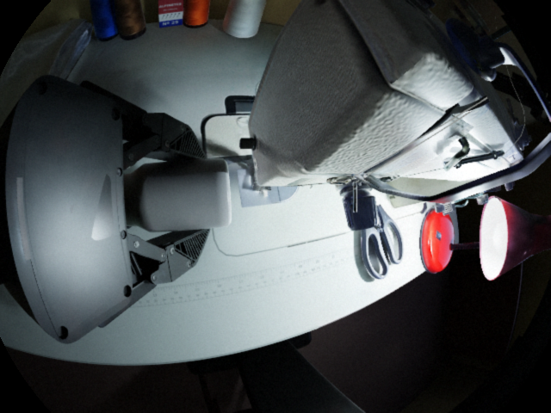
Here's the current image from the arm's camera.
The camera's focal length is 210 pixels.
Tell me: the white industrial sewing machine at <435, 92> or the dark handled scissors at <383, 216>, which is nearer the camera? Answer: The white industrial sewing machine
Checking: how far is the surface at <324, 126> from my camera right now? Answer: 2.9 inches
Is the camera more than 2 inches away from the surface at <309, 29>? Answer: Yes
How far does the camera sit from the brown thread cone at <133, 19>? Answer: 7.0 inches
